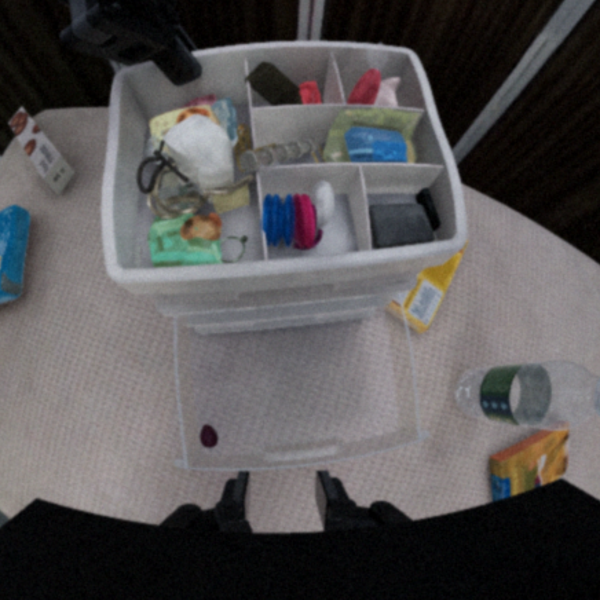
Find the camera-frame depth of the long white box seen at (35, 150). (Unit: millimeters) Roughly 362 mm
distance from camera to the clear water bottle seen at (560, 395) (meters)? Roughly 0.192 m
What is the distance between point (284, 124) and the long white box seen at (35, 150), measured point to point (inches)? Roughly 18.2 in
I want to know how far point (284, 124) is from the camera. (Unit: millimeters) Roughly 190 mm
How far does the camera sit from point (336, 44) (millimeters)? Roughly 174 mm
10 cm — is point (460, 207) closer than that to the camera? No
